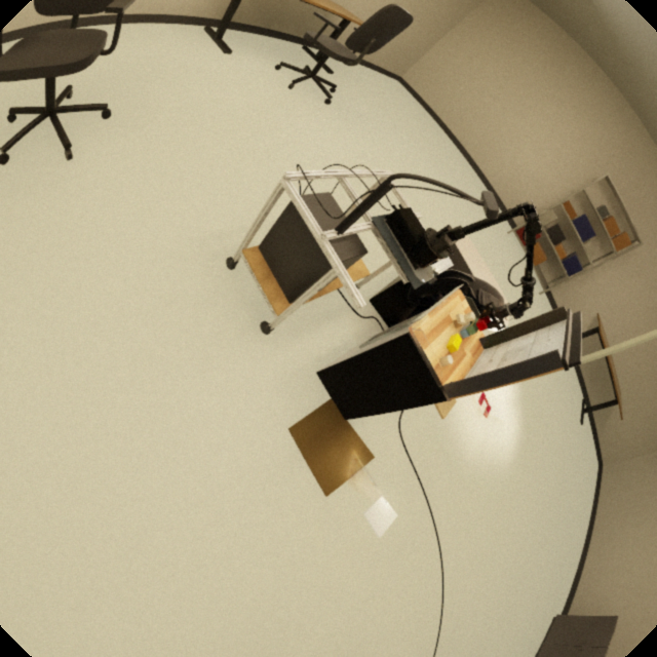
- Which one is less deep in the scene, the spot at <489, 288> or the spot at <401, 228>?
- The spot at <401, 228> sits closer.
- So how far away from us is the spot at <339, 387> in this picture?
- 117.9 centimetres.
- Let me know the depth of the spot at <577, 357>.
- The spot at <577, 357> sits about 53.8 centimetres away.
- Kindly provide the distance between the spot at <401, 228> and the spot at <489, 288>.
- Straight line: 70.4 centimetres.
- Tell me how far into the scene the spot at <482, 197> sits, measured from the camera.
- I'd say 57.4 centimetres.
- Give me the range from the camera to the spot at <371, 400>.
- 107.6 centimetres from the camera.
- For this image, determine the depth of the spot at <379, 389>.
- Roughly 102.3 centimetres from the viewpoint.
